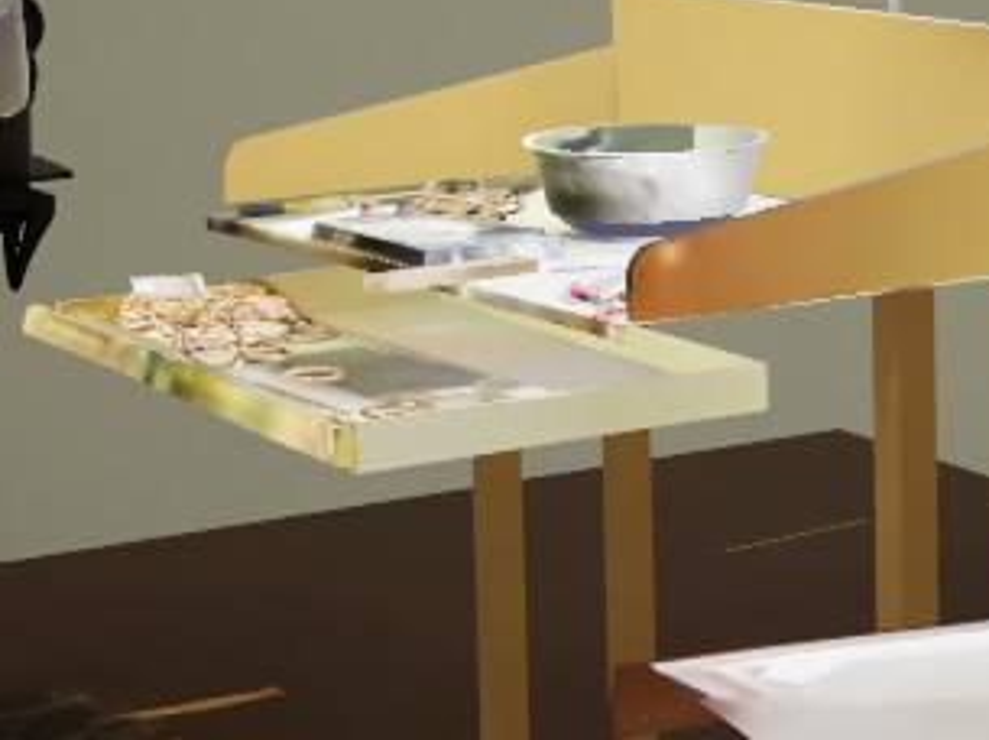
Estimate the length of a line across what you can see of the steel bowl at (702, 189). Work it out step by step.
Real span ≈ 20.3 cm
Edge pixels: (538, 180), (751, 180)
Apparent span = 751 - 538 = 213 px
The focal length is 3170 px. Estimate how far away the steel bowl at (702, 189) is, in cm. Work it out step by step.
Depth = focal length × real span / apparent span = 3170 × 20.3 / 213 = 302.1 cm
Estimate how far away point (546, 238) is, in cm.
289.5
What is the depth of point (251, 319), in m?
2.901
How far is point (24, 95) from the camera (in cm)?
241.9
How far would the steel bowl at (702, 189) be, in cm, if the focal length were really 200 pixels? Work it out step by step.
Depth = focal length × real span / apparent span = 200 × 20.3 / 213 = 19.1 cm
